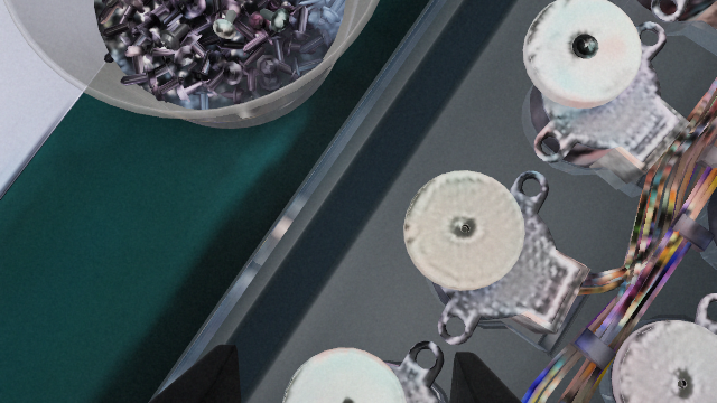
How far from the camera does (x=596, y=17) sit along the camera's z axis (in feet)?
0.457

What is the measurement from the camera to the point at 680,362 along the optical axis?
5.03 inches

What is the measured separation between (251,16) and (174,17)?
0.054 ft

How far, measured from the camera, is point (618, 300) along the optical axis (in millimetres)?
143

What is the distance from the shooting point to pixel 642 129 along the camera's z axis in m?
0.145

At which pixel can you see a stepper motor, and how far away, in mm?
(595, 122), 145 mm

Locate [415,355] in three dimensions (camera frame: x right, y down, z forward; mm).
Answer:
(11, 29, 137)

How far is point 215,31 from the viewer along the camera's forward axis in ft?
0.494

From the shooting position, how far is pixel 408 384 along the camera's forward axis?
136 mm

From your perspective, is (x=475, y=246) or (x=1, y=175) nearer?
(x=475, y=246)

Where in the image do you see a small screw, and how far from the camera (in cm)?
(282, 19), 15.0 cm

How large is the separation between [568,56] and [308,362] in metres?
0.074

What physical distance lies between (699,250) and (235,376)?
0.094 m

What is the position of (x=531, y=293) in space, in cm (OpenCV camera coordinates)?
(3.3, 1.8, 13.9)

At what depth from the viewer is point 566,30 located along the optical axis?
0.139 meters

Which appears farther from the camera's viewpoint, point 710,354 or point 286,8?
point 286,8

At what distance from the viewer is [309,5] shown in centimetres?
15.5

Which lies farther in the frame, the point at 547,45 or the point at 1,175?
the point at 1,175

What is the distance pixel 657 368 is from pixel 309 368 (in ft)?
0.199
